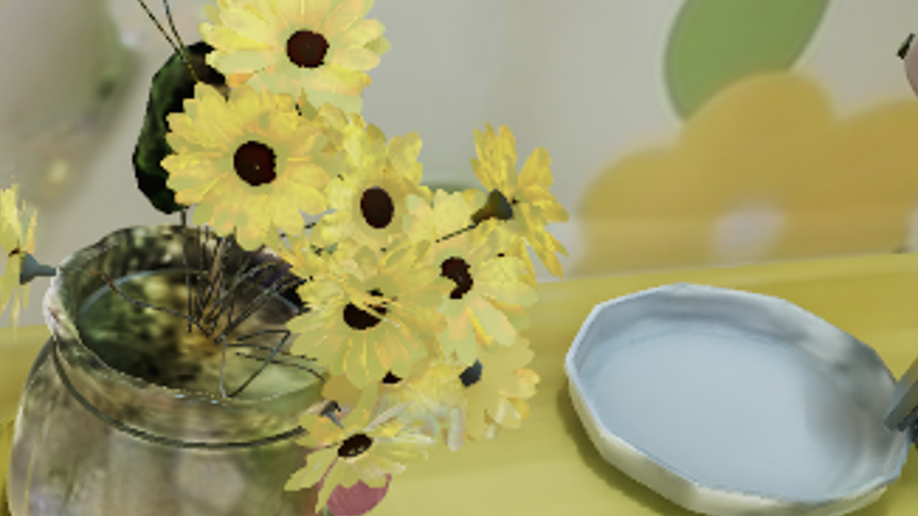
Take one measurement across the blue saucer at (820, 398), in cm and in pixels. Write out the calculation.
Real size ≈ 11.0 cm
Opposite edges: (581, 327), (892, 482)
Size in pixels = √((892 - 581)² + (482 - 327)²) = 347 px
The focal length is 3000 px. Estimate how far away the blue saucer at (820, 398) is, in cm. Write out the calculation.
Depth = focal length · real size / size in pixels = 3000 · 11.0 / 347 = 95.1 cm
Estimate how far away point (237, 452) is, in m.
0.78
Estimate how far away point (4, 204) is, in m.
0.73
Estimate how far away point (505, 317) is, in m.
0.72
